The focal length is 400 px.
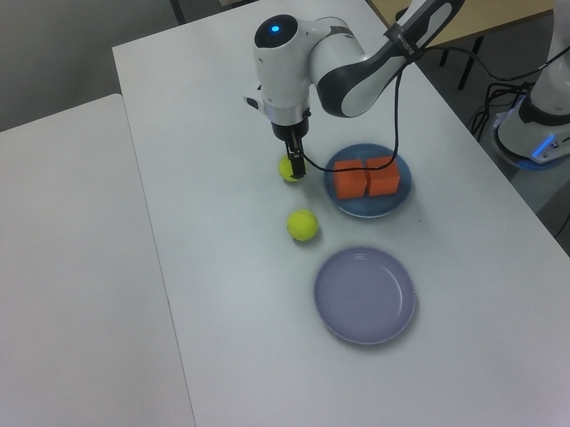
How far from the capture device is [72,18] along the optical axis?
1352mm

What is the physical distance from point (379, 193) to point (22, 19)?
1.237 metres

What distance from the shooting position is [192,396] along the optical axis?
0.744m

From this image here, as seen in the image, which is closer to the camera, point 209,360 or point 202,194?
point 209,360

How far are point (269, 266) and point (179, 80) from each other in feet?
2.122

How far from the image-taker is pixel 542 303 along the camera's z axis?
0.763m

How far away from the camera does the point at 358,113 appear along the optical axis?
0.637m

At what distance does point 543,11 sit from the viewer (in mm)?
1233

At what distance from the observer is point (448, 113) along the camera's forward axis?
1.003 metres

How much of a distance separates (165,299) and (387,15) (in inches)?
43.94

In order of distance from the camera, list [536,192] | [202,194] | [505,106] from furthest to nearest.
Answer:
[505,106] > [536,192] > [202,194]

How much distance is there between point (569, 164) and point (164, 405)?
119.5 cm

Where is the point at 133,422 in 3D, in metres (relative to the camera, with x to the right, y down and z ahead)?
(-0.280, 0.389, 0.733)

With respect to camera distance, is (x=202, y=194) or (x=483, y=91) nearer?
(x=202, y=194)

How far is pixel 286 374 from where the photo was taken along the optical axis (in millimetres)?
747

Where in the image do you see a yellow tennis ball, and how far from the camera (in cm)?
(296, 223), 82.4 cm

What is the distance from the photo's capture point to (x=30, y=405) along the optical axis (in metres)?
0.767

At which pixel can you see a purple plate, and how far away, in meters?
[382, 288], 0.799 meters

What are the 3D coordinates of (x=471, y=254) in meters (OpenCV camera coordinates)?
(0.389, 0.086, 0.822)
